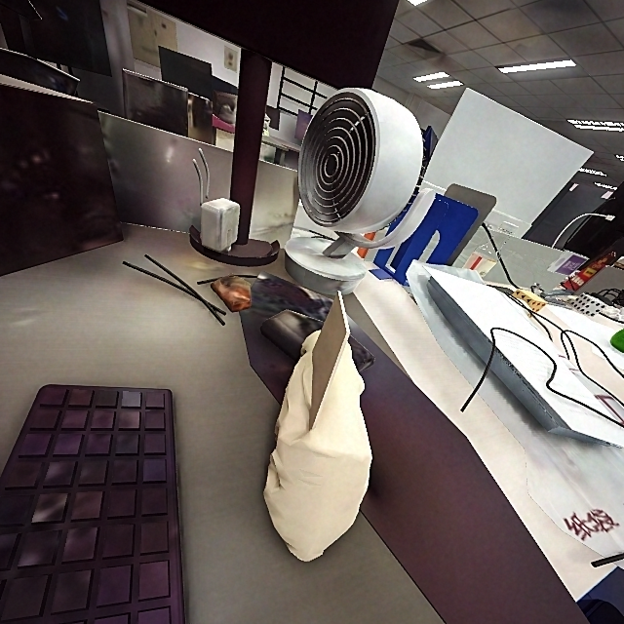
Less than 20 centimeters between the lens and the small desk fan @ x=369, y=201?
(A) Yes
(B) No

B

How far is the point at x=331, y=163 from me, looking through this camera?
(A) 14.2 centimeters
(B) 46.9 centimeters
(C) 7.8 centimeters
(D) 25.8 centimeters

B

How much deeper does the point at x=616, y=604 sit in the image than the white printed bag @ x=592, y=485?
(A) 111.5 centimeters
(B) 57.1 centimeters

B

